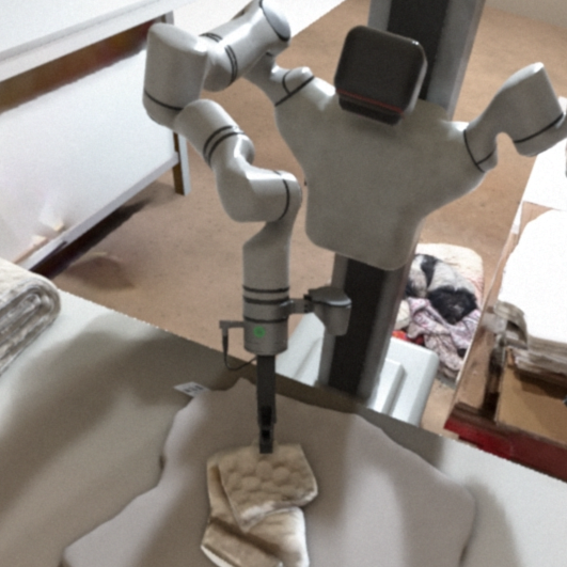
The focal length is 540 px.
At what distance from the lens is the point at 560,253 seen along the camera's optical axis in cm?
109.1

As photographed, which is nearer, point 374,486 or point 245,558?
point 245,558

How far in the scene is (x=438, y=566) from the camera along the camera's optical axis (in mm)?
643

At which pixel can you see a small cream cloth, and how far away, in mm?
[257,486], 703 mm

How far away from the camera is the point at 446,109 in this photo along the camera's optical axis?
0.976 meters

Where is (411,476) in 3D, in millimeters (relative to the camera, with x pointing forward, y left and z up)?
(743, -189, -286)

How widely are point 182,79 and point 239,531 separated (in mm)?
561

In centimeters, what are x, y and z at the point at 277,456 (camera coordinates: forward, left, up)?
(72.2, 0.7, -23.9)

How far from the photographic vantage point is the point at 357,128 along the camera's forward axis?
87.7 centimetres

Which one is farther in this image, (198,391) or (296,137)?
(296,137)

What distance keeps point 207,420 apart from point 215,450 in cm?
5.4

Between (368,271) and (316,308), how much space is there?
602mm

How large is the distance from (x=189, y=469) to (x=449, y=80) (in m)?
0.755

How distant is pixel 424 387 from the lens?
1.625m

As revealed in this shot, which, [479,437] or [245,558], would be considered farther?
[479,437]

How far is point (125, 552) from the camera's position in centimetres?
66.0

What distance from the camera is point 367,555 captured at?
0.655 m

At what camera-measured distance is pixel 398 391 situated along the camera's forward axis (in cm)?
159.6
